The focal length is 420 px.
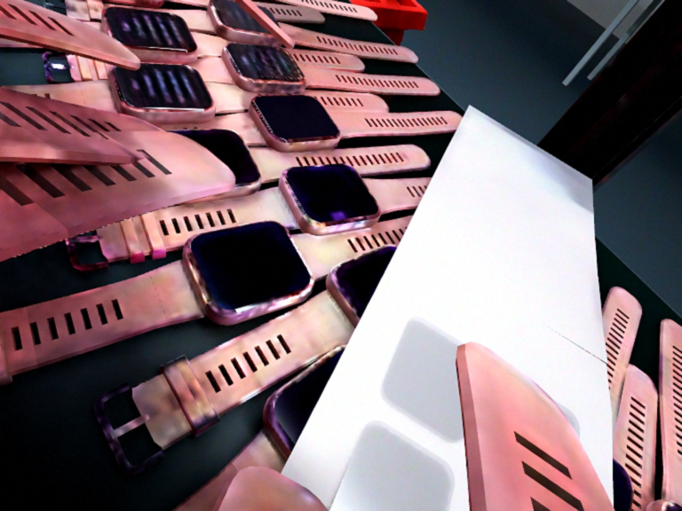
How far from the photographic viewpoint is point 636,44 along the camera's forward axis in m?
0.496

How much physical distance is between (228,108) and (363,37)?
6.82 inches

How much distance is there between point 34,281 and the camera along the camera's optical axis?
13.9 cm

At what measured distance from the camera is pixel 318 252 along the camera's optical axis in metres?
0.180

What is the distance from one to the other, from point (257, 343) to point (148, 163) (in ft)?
0.280

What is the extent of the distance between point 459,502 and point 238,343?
8.8 cm

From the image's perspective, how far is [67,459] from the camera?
11.5 cm

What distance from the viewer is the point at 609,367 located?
0.675 ft

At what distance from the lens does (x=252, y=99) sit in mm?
218

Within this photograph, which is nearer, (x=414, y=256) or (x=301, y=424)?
(x=301, y=424)

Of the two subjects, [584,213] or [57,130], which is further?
[584,213]

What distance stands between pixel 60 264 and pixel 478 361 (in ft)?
0.477

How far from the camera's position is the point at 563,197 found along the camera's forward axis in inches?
11.21

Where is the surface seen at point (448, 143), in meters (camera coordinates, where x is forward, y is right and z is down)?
(0.284, 0.073, -0.076)

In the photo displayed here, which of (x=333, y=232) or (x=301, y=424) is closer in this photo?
(x=301, y=424)

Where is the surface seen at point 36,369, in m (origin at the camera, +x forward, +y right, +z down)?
(0.125, -0.091, 0.034)

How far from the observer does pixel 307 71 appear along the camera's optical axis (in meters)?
0.264
